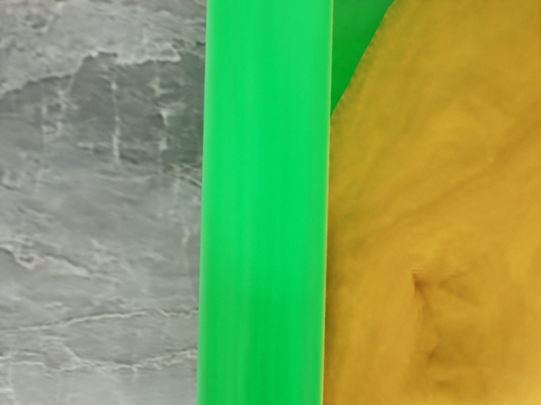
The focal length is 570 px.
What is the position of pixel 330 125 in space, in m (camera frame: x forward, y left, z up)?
(0.127, -0.014, 0.017)

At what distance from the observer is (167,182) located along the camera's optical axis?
0.187 m

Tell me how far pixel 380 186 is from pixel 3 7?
0.141m

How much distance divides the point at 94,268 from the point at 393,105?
0.116m

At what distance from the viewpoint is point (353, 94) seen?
0.124 m

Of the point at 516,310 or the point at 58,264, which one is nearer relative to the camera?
the point at 516,310

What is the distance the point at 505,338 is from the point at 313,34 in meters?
0.072

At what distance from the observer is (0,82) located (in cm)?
17.7

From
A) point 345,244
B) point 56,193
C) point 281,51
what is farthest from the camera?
point 56,193

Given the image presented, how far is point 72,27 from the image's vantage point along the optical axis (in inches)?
7.09

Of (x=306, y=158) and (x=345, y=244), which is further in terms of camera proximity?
(x=345, y=244)

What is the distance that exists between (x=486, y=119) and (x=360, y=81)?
32 mm

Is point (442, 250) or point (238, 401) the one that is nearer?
point (238, 401)

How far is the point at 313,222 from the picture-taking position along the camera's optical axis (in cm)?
6.7

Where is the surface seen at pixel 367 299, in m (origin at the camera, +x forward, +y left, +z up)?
(0.096, -0.016, -0.017)

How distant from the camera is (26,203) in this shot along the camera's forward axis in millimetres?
179

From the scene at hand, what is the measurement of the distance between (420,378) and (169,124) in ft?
0.375

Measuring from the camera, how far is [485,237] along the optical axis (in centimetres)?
9.9

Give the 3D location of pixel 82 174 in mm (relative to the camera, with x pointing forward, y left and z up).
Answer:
(182, 60, 9)

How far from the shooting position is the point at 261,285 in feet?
0.215

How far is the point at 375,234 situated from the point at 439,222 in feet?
0.038

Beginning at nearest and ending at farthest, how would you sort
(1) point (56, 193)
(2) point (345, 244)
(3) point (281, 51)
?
(3) point (281, 51) → (2) point (345, 244) → (1) point (56, 193)

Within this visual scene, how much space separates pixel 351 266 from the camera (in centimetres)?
9.5
